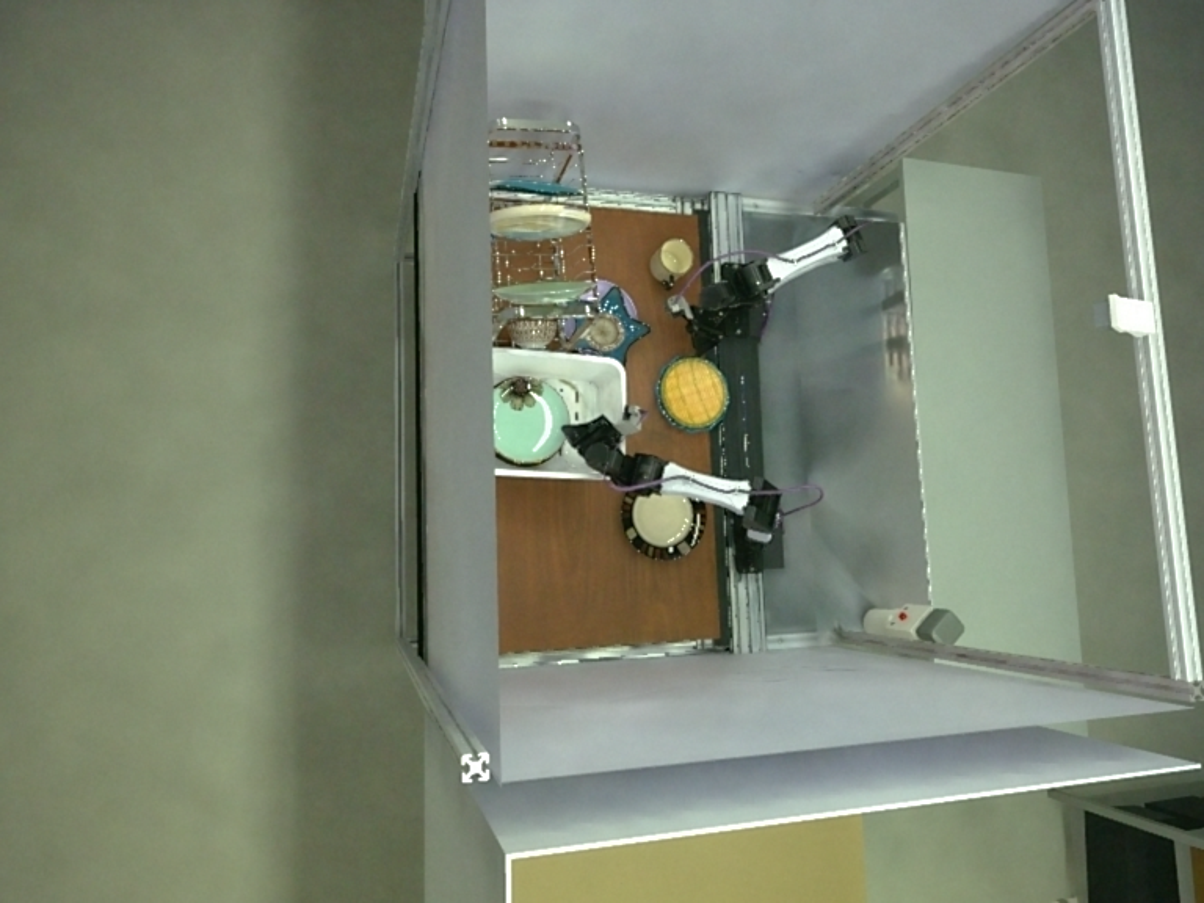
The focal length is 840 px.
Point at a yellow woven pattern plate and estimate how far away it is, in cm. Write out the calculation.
Position in the image: (684, 383)
Opposite edges: (669, 368), (717, 416)
Apparent size = √((717 - 669)² + (416 - 368)²) = 68 px
True size ≈ 17.5 cm
Distance = focal length × true size / apparent size = 840 × 17.5 / 68 = 216.2 cm
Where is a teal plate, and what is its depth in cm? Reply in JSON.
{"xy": [510, 184], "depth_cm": 156.2}
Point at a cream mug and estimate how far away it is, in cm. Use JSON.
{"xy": [665, 270], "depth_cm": 209.7}
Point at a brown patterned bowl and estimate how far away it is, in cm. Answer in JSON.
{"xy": [524, 333], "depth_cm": 191.5}
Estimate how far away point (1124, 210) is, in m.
1.391
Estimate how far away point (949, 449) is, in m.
2.411
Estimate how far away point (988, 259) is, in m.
2.536
